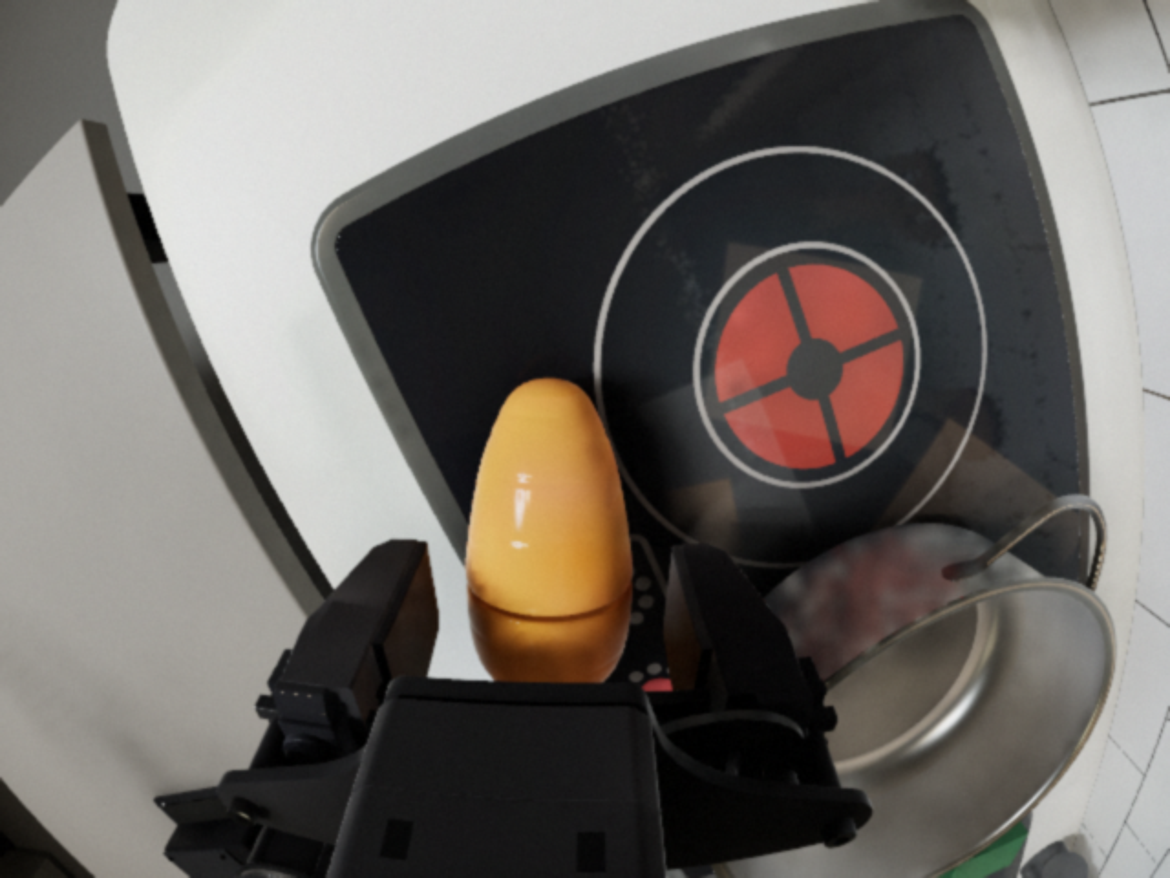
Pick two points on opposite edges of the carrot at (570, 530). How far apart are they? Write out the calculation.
Actual size ~ 3.3 cm
Edges: (468, 530), (628, 530)
Size in the image = 628 - 468 = 160 px
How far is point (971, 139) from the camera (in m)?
0.118
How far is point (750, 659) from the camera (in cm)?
8.7
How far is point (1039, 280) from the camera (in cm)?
12.8
